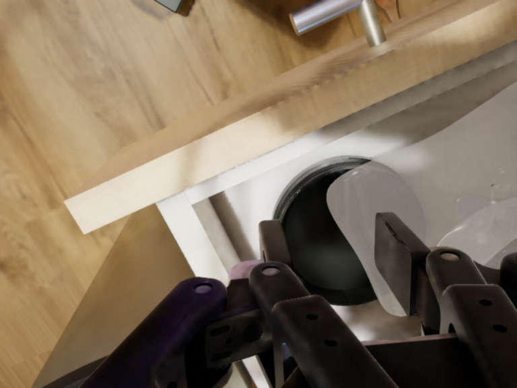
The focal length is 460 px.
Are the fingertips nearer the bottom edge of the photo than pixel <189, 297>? No.
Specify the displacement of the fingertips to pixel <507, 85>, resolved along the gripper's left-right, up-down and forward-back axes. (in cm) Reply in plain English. Roughly 14.0 cm to the right, 4.4 cm up and 13.0 cm forward.
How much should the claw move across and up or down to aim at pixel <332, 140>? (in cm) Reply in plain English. Needs 1.8 cm to the right and 2.1 cm up to point at pixel <332, 140>.
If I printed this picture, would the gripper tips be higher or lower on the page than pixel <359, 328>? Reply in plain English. In the picture, the gripper tips appear higher than pixel <359, 328>.
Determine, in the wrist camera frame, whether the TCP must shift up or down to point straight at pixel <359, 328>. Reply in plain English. That's a move down.
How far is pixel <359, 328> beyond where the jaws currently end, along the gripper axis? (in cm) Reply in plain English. It's 12.9 cm.
